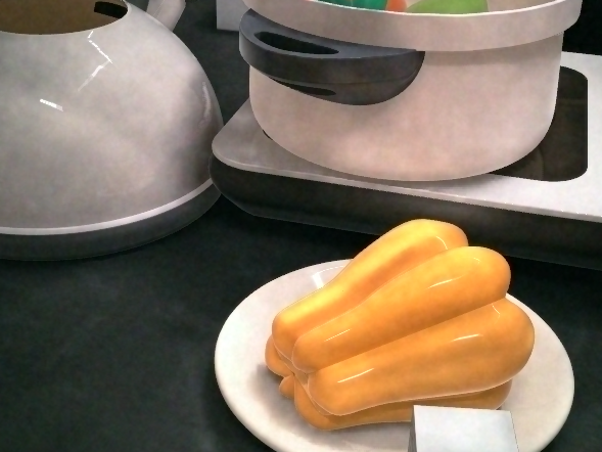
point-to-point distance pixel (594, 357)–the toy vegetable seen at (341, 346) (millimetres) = 92
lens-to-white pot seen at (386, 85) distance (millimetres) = 264
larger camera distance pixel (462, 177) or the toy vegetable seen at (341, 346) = pixel (462, 177)
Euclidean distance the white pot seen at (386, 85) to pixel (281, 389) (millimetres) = 91
